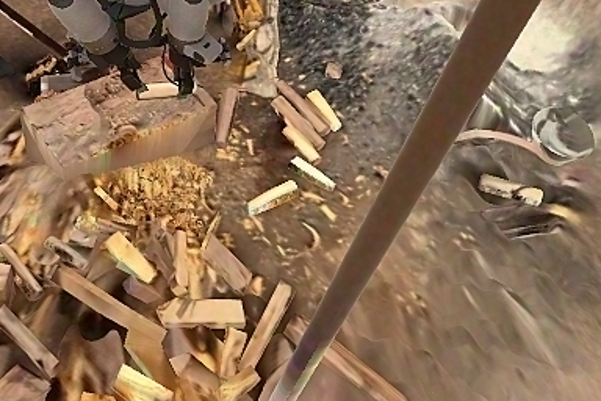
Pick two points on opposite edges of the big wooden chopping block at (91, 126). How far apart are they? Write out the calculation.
Real size ≈ 48.3 cm
Edge pixels: (25, 141), (212, 99)
Size in pixels = √((212 - 25)² + (141 - 99)²) = 192 px
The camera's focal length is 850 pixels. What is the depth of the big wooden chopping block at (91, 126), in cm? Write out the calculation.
Distance from the camera = focal length × real size / size in pixels = 850 × 48.3 / 192 = 213.8 cm
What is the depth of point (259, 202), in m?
2.310
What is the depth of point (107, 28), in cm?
191.2
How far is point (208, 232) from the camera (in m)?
2.222
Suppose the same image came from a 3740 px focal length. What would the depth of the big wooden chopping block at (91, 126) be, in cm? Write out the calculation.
Distance from the camera = focal length × real size / size in pixels = 3740 × 48.3 / 192 = 940.8 cm
